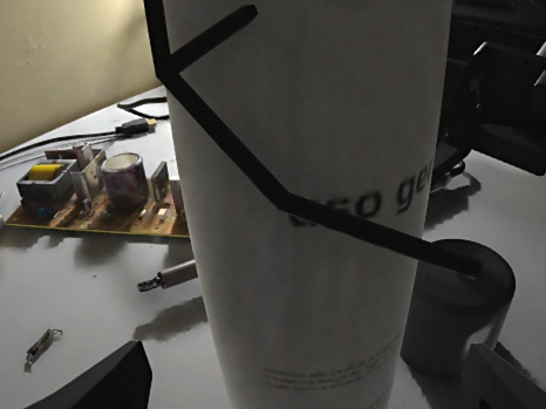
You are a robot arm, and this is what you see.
**Question:** Compute the norm of the vector from the point at (205, 179) to the point at (179, 268).
a) 112 millimeters b) 191 millimeters
**Answer:** b

**Question:** How far is the point at (476, 359) from me, looking through this camera?
a) 98 millimeters b) 210 millimeters
**Answer:** a

**Question:** Any idea how far the point at (443, 21) is from the circuit board at (55, 196)?
a) 335 millimeters b) 175 millimeters
**Answer:** a

